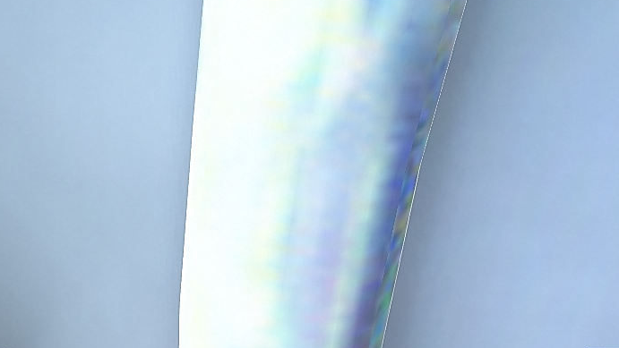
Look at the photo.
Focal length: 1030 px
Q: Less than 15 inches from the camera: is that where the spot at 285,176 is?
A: yes
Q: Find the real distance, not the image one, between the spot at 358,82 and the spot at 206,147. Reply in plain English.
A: Looks like 1.3 inches.
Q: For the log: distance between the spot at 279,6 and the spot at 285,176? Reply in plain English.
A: Close to 1.2 inches.
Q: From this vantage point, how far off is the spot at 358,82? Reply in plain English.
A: That's 7.1 inches.
